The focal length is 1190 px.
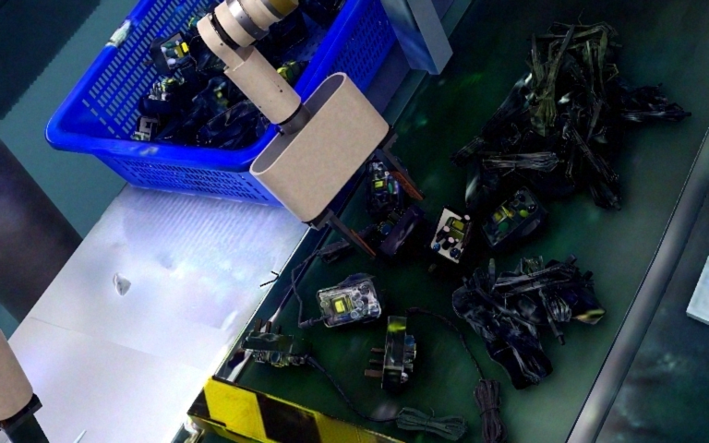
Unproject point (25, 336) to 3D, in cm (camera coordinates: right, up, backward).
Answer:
(-43.2, -15.1, -156.2)

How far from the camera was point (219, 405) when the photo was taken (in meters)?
1.324

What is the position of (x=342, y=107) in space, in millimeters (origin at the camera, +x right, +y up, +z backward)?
(-14, 125, -1307)

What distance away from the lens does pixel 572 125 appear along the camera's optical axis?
4.481ft

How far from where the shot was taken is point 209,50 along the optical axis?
1687mm

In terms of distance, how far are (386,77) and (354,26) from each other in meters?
0.100

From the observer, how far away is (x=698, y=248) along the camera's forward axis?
4.143ft

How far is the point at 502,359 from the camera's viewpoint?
4.047 ft

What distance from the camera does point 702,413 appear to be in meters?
1.136

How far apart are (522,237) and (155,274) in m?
0.494

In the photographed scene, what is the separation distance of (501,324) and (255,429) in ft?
0.953

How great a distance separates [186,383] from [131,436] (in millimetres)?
87

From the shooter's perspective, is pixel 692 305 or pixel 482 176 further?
pixel 482 176

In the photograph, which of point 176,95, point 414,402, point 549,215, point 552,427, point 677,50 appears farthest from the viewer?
point 176,95

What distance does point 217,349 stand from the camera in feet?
4.653

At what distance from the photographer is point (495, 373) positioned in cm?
125.8

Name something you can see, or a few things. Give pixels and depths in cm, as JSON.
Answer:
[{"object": "black module", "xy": [388, 249], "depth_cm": 137.7}, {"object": "dark bundled cable", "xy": [489, 388], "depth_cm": 122.1}, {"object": "blue plastic basket", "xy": [74, 126], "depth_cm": 161.9}, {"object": "electronic module", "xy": [364, 287], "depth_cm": 133.7}]

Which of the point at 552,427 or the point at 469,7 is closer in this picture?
the point at 552,427
